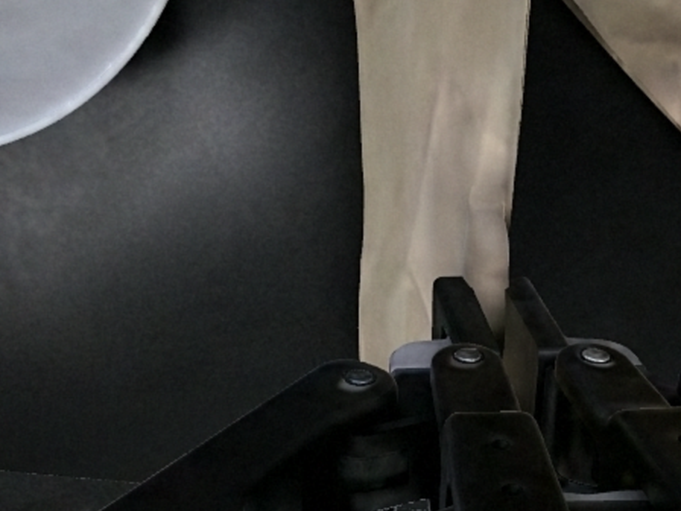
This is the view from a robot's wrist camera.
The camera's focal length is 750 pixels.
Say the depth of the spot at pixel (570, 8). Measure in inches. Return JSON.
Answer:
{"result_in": 10.4}
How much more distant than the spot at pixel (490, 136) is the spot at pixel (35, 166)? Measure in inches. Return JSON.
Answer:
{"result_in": 4.6}
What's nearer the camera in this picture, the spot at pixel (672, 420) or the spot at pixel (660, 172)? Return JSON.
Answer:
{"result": "spot at pixel (672, 420)"}
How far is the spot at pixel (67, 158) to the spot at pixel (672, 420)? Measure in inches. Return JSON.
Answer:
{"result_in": 9.5}
